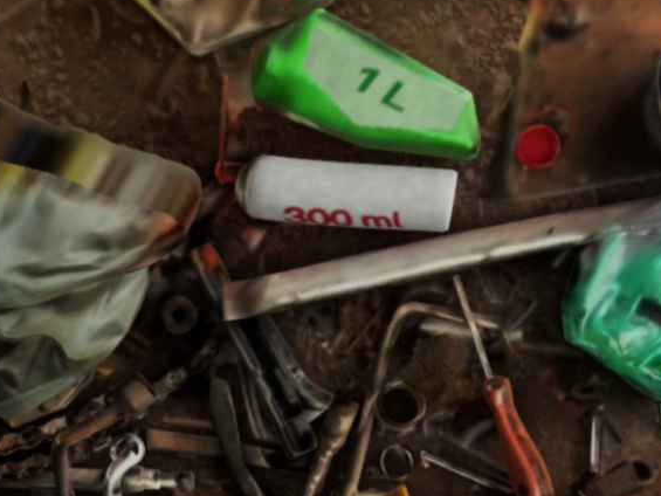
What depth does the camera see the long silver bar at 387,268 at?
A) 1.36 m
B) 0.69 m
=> A
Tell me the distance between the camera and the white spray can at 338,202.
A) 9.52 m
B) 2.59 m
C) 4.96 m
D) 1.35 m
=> D
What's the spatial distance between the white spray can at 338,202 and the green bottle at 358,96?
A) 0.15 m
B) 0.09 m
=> B
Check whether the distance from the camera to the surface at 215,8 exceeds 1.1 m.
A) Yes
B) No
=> A
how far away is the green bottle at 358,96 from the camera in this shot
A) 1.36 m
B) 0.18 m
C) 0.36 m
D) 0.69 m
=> A
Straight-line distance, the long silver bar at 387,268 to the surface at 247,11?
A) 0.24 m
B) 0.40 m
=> A
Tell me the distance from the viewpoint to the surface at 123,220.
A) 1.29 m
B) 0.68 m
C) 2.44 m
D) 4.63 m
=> A
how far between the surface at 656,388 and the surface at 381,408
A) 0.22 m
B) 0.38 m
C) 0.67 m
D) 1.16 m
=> A
